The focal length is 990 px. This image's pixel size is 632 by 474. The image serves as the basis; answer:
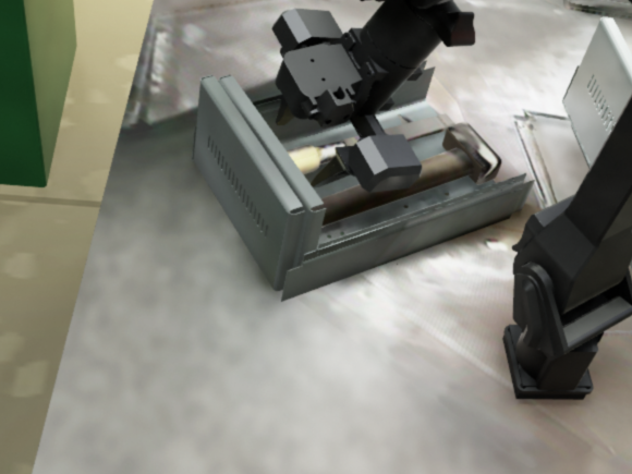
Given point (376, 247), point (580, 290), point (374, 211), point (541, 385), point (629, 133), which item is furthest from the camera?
point (374, 211)

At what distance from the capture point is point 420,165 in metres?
0.848

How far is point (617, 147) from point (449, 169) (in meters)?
0.310

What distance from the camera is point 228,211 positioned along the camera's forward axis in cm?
89.7

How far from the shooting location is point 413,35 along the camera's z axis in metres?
0.788

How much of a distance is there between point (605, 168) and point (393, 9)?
0.747ft

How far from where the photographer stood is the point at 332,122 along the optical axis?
0.804 m

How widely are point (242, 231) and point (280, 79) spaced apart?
145 mm

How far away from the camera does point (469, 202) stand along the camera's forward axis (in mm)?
892

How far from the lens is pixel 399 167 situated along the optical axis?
829 mm

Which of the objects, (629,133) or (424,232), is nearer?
(629,133)

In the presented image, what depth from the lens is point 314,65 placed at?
80.9 cm

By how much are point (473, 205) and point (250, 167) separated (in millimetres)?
214

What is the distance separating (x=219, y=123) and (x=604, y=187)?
0.340m

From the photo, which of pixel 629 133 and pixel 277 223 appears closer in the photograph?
pixel 629 133

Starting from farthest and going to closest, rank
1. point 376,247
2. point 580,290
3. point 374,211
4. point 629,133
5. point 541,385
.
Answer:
point 374,211
point 376,247
point 541,385
point 580,290
point 629,133

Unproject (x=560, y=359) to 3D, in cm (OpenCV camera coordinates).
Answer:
(19.1, 9.5, 77.0)

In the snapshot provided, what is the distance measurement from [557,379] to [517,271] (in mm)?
107

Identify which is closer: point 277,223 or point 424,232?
point 277,223

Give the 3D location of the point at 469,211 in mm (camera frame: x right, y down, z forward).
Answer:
(140, -23, 904)

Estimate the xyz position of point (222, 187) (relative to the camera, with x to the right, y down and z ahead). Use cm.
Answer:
(-8.4, -4.4, 89.2)

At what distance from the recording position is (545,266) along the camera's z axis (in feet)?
2.392

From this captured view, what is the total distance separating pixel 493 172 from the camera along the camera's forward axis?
37.82 inches
